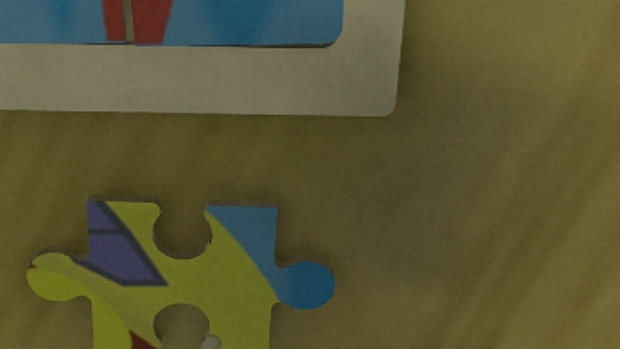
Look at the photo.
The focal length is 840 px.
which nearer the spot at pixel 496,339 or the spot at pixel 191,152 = The spot at pixel 191,152.
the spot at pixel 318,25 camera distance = 4.7in.
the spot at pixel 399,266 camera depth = 5.7in.
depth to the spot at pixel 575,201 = 5.5in.
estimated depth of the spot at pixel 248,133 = 5.2in.
